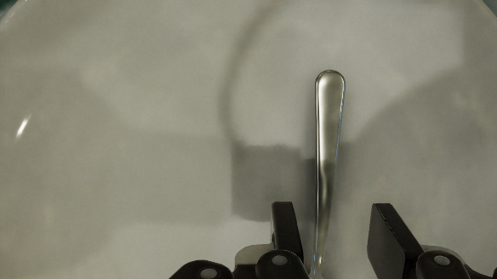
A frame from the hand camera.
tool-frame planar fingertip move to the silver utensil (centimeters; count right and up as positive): [0, 5]
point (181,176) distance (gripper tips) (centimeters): 6
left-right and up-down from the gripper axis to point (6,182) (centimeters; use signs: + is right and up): [-11, 2]
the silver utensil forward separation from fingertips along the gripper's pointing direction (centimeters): 2
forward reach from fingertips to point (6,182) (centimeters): 1
